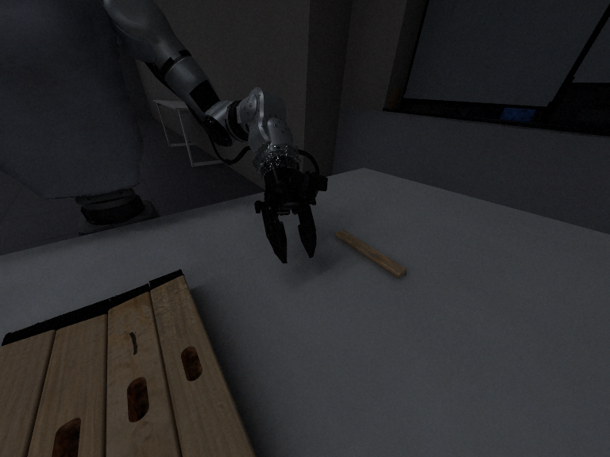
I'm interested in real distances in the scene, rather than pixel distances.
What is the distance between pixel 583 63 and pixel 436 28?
0.81 meters

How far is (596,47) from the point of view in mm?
952

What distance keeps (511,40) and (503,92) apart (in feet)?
0.83

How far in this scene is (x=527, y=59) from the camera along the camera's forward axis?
1111mm

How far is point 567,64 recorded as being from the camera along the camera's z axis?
3.360ft

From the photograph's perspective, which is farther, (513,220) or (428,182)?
(428,182)

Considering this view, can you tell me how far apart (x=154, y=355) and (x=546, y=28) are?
2.00 m

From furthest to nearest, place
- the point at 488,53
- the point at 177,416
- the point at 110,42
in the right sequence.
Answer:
the point at 488,53 → the point at 110,42 → the point at 177,416

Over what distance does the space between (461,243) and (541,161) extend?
117.9 cm

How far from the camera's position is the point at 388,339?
22.7 centimetres

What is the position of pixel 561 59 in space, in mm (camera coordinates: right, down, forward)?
(1333, -880, 1031)

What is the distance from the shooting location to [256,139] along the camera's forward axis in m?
0.28

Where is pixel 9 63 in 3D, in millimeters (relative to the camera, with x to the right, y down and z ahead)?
(-348, -194, 234)

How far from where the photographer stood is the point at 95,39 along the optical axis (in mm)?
275

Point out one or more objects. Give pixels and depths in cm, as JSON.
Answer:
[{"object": "slotted wooden plank", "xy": [204, 384], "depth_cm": 15.0}, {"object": "short wooden crossbar", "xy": [385, 261], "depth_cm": 32.7}]

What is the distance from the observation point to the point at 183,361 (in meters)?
0.17

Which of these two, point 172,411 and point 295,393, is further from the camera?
point 295,393

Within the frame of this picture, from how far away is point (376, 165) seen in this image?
68.29 inches
